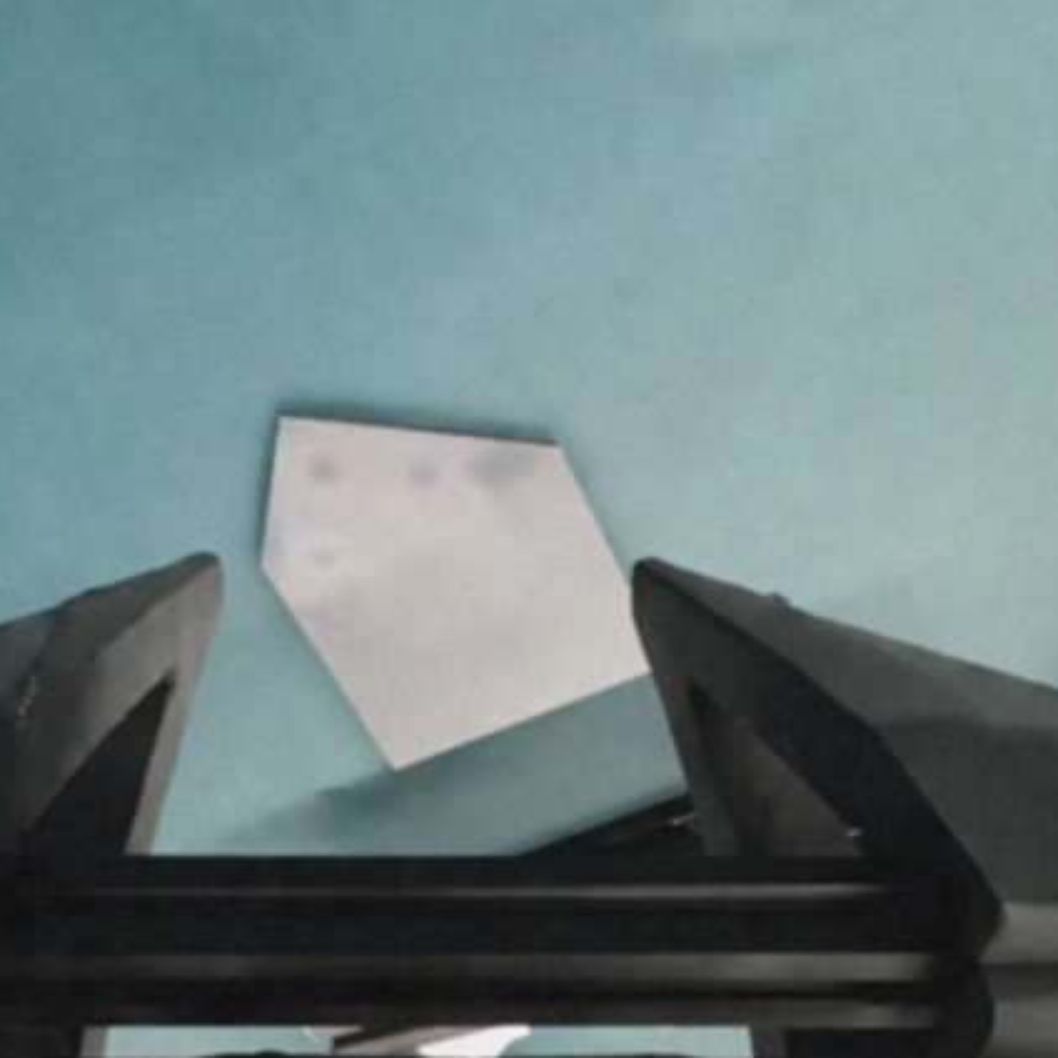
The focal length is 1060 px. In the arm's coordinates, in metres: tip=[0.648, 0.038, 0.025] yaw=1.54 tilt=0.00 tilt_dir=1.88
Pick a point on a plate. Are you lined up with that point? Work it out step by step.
Plate: pixel (410, 617)
Spot straight below the gripper: (420, 418)
Error right in the image ≈ -0.001 m
Error up in the image ≈ -0.046 m
Image right, in the arm's axes = (cos(yaw), sin(yaw)) = (cos(1.54), sin(1.54)) = (0.031, 1.000)
Image up, in the arm's axes = (-sin(yaw), cos(yaw)) = (-1.000, 0.031)
Move = error right · image right + error up · image up = -0.001 · (0.031, 1.000) + (-0.046) · (-1.000, 0.031) = (0.046, -0.002) m
New position = tip + move = (0.648, 0.038) + (0.046, -0.002) = (0.694, 0.036) m
Length of the move = √(0.046² + (-0.002)²) = 0.046 m
Lined up (within 0.02 m)? 0.046 ≥ 0.02, so no
